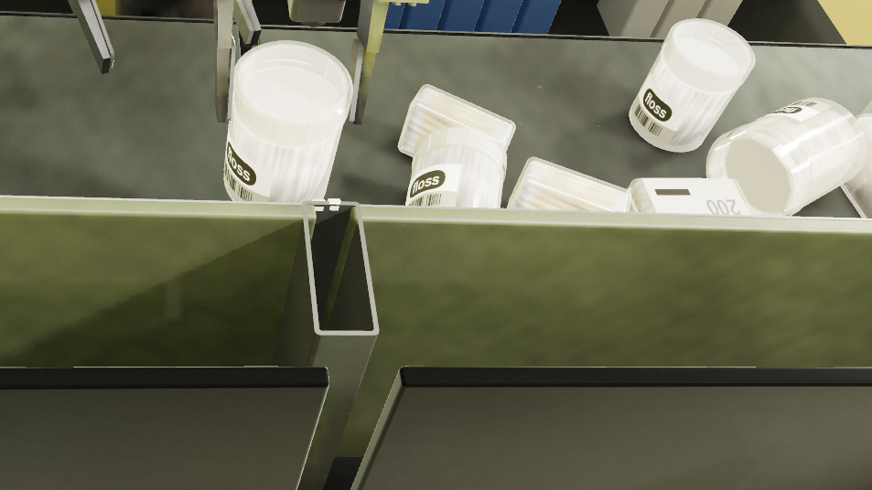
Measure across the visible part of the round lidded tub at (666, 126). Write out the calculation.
Physical size ~ 6.0 cm
Opposite edges: (640, 87), (713, 126)
Apparent size = sqrt((713 - 640)**2 + (126 - 87)**2) = 83 px
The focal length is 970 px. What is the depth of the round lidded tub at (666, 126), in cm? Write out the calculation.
Depth = focal length * physical size / apparent size = 970 * 6.0 / 83 = 70.1 cm
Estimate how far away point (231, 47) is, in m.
0.49
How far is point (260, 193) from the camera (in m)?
0.53
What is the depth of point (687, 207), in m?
0.64
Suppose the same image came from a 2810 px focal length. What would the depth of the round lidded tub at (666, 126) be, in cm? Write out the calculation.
Depth = focal length * physical size / apparent size = 2810 * 6.0 / 83 = 203.1 cm
